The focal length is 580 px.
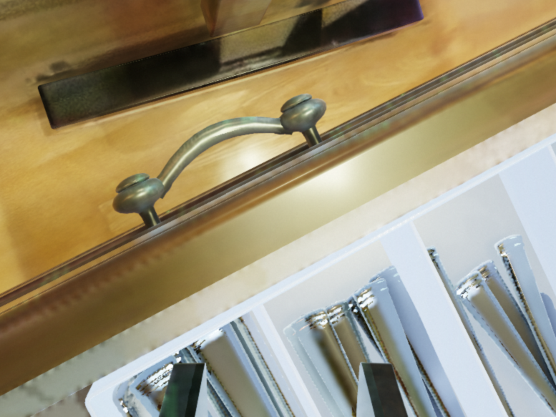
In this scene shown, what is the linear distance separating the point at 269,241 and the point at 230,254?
0.011 meters

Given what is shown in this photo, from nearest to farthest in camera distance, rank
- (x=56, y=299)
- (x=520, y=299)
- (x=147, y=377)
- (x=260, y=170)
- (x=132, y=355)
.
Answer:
(x=56, y=299), (x=132, y=355), (x=147, y=377), (x=260, y=170), (x=520, y=299)

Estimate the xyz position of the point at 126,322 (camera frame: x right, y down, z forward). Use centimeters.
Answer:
(-4.1, 3.1, 15.7)

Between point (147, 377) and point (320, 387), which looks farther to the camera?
point (320, 387)

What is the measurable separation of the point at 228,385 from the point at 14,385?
10.8 centimetres

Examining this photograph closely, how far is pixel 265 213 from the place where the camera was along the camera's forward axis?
0.536 feet

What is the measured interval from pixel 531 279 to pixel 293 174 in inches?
7.04

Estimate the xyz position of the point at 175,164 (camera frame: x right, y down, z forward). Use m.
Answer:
(-0.041, -0.018, 0.233)

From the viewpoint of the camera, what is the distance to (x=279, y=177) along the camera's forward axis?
16.7 cm

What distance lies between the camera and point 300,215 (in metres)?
0.165

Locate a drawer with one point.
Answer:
[401,151]

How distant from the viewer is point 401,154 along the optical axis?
0.170 metres

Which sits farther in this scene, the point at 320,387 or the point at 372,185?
the point at 320,387

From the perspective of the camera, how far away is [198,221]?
0.162 metres

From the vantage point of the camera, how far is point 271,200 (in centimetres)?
16.3

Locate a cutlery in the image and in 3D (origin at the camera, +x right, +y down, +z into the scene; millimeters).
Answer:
[478, 290], at (97, 39, 285)

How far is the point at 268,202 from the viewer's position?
0.163 m

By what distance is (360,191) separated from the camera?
16.8cm
